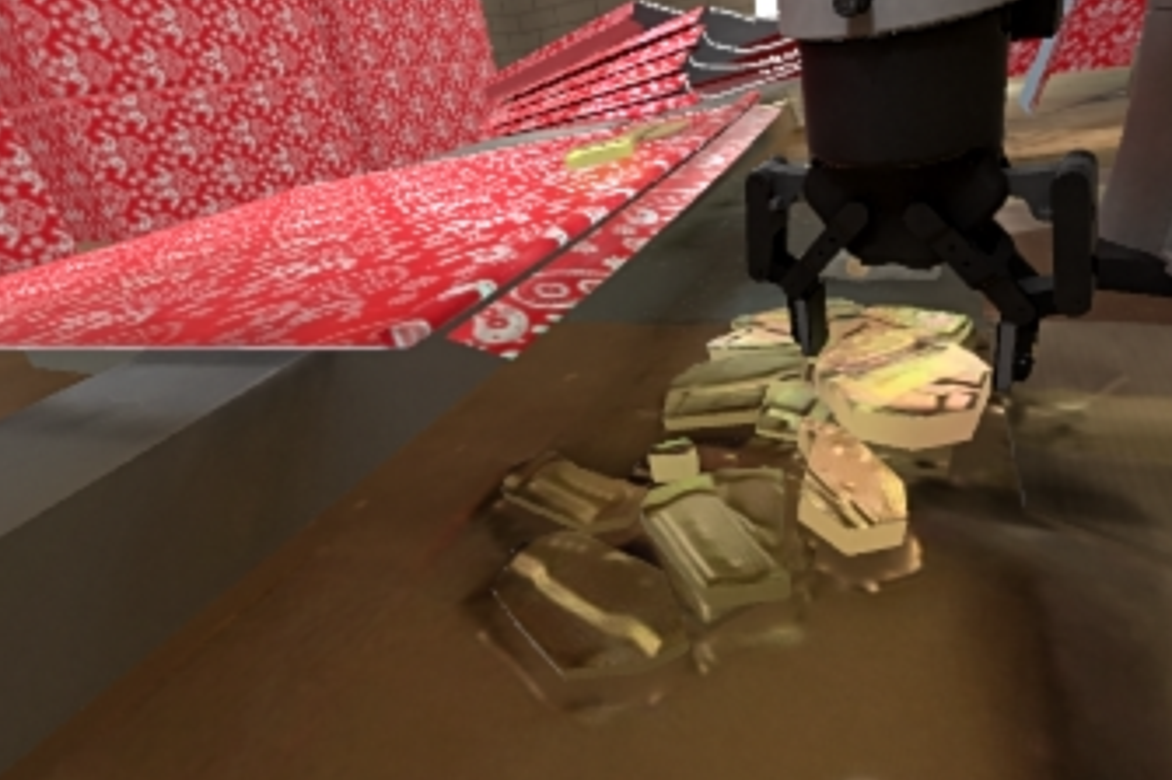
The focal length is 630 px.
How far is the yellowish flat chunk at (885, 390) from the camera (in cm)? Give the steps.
Actual size ≈ 7.5 cm
Edges: (822, 396), (990, 382)
Apparent size = √((990 - 822)² + (396 - 382)²) = 169 px
Distance = focal length × actual size / apparent size = 630 × 7.5 / 169 = 28.0 cm
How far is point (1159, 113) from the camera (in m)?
0.373
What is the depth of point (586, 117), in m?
1.338
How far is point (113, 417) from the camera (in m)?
0.258
